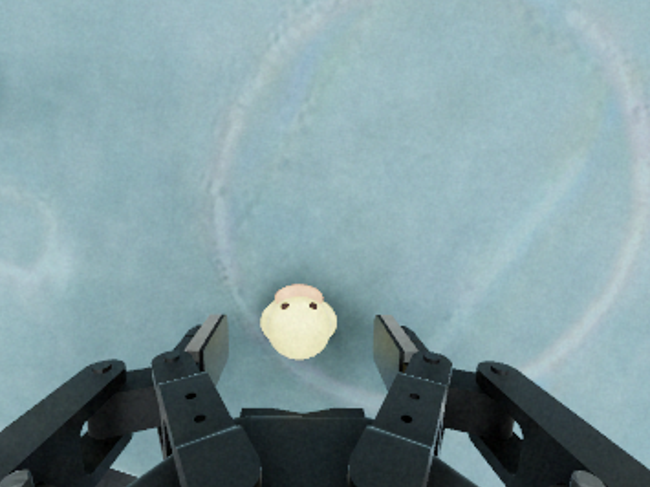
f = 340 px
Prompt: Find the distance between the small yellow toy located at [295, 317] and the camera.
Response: 144 mm

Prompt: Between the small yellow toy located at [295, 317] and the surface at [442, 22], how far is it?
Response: 147 mm

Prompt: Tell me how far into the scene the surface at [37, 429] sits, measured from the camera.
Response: 68 mm

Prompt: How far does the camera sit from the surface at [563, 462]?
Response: 73 mm

